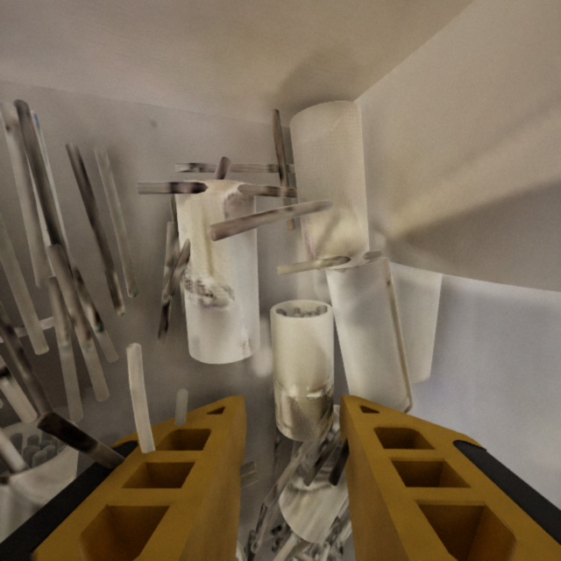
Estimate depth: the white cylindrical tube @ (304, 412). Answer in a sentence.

The picture puts the white cylindrical tube @ (304, 412) at a depth of 82 mm.

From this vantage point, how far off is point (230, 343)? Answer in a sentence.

The distance between the camera and point (230, 343) comes out to 68 mm.

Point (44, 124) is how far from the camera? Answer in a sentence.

In this image, the depth of point (44, 124) is roughly 63 mm.

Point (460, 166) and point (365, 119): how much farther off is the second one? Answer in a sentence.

Seen from the camera, point (365, 119) lies further off than point (460, 166) by about 26 mm.

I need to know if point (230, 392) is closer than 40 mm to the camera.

No.

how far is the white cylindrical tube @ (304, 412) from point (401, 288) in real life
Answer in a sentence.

Between point (401, 288) and the white cylindrical tube @ (304, 412), the distance is 54 mm.

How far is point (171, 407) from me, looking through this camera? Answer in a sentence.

In camera coordinates, point (171, 407) has a depth of 87 mm.

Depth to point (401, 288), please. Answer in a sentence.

The camera depth at point (401, 288) is 95 mm.

